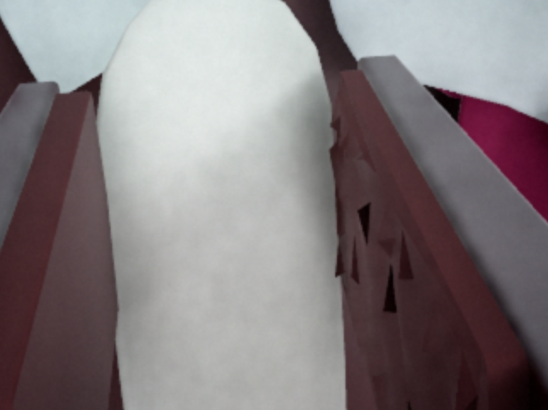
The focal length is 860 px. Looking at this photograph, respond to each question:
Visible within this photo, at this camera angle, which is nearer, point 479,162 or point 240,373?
point 479,162

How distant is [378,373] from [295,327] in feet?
0.06

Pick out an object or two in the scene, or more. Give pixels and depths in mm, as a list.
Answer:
- plain white tag (182, 67): 79 mm

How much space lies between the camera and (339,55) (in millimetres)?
131

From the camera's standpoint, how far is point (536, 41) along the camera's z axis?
0.12 m

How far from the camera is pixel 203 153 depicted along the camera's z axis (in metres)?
0.08

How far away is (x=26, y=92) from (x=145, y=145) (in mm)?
12

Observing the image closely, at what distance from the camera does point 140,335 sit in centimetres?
8.3

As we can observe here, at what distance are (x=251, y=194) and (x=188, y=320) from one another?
0.044 feet

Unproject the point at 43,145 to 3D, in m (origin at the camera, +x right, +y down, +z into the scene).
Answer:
(-0.017, -0.005, 0.065)

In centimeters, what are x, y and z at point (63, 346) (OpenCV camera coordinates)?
(-1.3, 0.9, 5.3)

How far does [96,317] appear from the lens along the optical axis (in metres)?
0.07

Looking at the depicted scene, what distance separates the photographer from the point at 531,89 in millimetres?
120

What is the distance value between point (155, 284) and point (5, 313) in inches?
1.46

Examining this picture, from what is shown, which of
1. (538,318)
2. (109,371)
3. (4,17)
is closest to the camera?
(538,318)

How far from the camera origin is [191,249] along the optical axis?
0.08 meters

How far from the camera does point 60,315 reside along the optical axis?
0.05 m

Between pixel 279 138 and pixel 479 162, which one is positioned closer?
pixel 479 162
